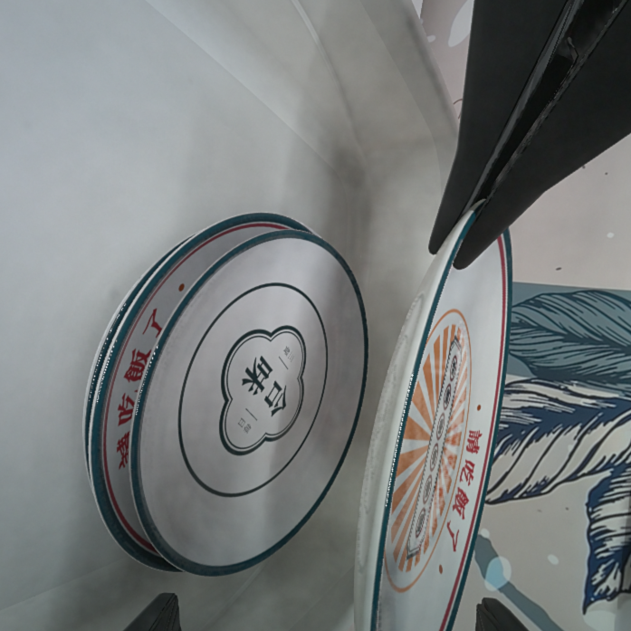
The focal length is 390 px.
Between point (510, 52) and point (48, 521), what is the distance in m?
0.22

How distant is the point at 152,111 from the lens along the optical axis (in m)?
0.18

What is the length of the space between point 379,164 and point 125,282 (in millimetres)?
218

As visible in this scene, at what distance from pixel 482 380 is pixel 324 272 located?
0.11 meters

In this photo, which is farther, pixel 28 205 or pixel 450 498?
pixel 450 498

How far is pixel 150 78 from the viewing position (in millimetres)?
174

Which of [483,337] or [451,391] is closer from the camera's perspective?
[451,391]

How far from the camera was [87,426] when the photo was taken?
143mm

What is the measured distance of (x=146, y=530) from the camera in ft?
0.48

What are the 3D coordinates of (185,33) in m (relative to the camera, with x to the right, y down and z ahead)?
(-0.064, -0.138, 0.185)

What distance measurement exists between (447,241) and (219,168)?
0.511 feet

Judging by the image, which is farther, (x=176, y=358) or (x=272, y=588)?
(x=272, y=588)

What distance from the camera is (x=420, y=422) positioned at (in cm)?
13.6

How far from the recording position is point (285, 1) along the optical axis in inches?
7.07

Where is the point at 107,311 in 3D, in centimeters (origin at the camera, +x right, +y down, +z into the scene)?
(-9.3, -0.2, 17.0)

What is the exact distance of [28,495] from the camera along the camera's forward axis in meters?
0.15

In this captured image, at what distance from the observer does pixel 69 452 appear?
16.5 cm
